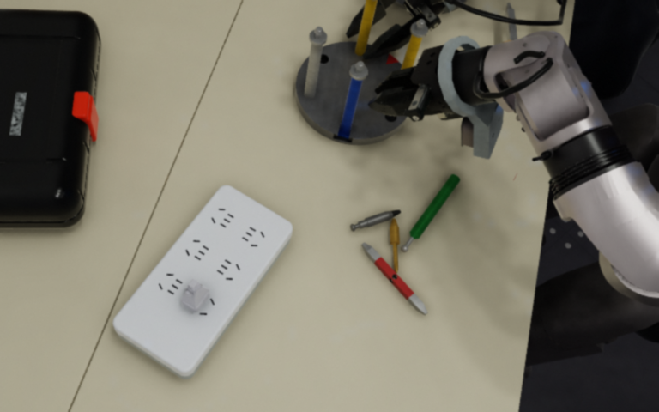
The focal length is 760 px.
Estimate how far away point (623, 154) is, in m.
0.57
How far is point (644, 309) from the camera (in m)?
0.87
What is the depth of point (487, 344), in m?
0.75
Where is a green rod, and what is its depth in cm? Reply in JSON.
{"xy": [445, 190], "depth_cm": 81.0}
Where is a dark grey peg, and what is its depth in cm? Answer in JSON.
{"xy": [385, 215], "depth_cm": 79.0}
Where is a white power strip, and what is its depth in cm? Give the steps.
Position in the image: (230, 239)
Endpoints: (147, 356), (258, 202)
Size in pixels = √((258 - 147)² + (356 - 202)²) = 190 px
Actual size ≈ 18.2 cm
Distance from the camera = focal length × actual size / size in pixels = 760 × 18.2 / 190 = 72.8 cm
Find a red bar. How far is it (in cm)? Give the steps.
Position in the image: (409, 296)
Endpoints: (362, 243), (426, 314)
Size in pixels = √((426 - 362)² + (314 - 243)²) = 96 px
Actual size ≈ 9.5 cm
Distance from the camera = focal length × actual size / size in pixels = 760 × 9.5 / 96 = 75.2 cm
